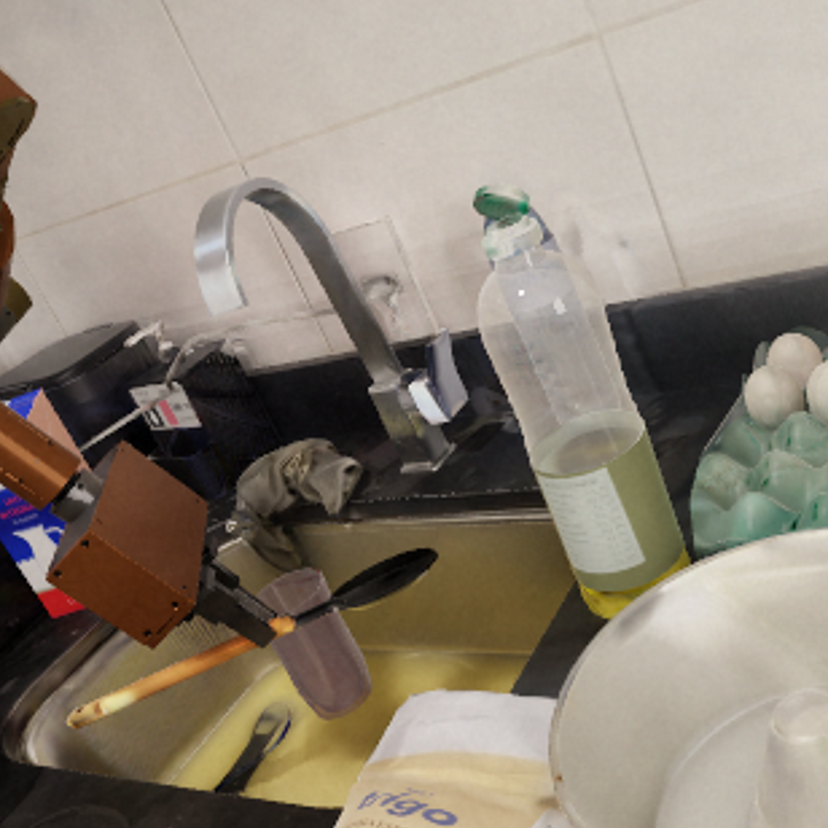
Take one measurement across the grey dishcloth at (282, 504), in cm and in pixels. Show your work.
Actual span ≈ 12.5 cm
Edge pixels: (253, 550), (324, 441)
Span in pixels = √((324 − 253)² + (550 − 441)²) = 130 px
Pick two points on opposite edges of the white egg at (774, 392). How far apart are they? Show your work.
Actual span ≈ 3.9 cm
Edge pixels: (750, 412), (795, 377)
Span in pixels = √((795 − 750)² + (412 − 377)²) = 57 px
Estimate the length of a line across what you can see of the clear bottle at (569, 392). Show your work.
Actual span ≈ 6.5 cm
Edge pixels: (516, 413), (623, 372)
Span in pixels = √((623 − 516)² + (413 − 372)²) = 115 px
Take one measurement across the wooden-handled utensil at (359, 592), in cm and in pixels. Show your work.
Actual span ≈ 13.0 cm
Edge pixels: (277, 634), (437, 554)
Span in pixels = √((437 − 277)² + (634 − 554)²) = 179 px
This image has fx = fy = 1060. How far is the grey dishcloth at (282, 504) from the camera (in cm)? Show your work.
Distance = focal length × actual span / span in pixels = 1060 × 12.5 / 130 = 101.9 cm
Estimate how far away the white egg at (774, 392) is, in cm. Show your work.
Distance = focal length × actual span / span in pixels = 1060 × 3.9 / 57 = 72.5 cm
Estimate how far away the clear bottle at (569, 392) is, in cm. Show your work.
Distance = focal length × actual span / span in pixels = 1060 × 6.5 / 115 = 59.9 cm
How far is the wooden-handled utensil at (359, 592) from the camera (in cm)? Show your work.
Distance = focal length × actual span / span in pixels = 1060 × 13.0 / 179 = 77.0 cm
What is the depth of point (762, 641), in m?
0.540
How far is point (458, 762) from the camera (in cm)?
52.4
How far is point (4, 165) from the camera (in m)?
0.435
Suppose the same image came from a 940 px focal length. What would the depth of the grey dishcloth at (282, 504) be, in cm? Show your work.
Distance = focal length × actual span / span in pixels = 940 × 12.5 / 130 = 90.4 cm
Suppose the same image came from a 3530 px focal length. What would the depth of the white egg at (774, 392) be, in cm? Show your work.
Distance = focal length × actual span / span in pixels = 3530 × 3.9 / 57 = 241.5 cm
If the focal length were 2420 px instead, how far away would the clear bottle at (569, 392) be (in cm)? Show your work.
Distance = focal length × actual span / span in pixels = 2420 × 6.5 / 115 = 136.8 cm
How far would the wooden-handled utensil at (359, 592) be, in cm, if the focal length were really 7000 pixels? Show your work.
Distance = focal length × actual span / span in pixels = 7000 × 13.0 / 179 = 508.4 cm
